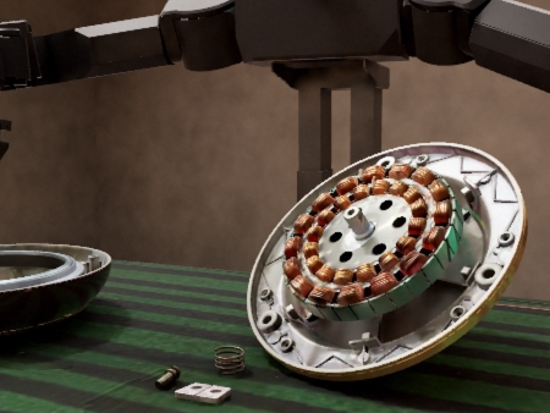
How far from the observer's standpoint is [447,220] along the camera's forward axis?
0.41 meters

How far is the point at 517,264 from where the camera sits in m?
0.39

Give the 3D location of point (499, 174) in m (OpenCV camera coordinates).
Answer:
(0.148, -0.021, 0.449)

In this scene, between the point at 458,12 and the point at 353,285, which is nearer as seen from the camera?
the point at 353,285

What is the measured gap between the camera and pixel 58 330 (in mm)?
514

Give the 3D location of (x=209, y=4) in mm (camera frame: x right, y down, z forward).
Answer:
(-106, -328, 1098)

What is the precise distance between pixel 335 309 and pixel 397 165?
118 millimetres

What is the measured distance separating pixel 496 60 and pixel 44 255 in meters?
0.66

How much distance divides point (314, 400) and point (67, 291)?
20.4cm

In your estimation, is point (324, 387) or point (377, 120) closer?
point (324, 387)

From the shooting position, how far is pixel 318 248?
46.0cm

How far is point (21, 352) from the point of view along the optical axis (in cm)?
46.5

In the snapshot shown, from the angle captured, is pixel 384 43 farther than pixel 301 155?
No

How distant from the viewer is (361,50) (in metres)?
1.02

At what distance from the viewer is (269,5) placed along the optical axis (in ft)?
3.49

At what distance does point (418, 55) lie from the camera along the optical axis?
103.8 cm

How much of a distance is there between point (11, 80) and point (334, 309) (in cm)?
71.7
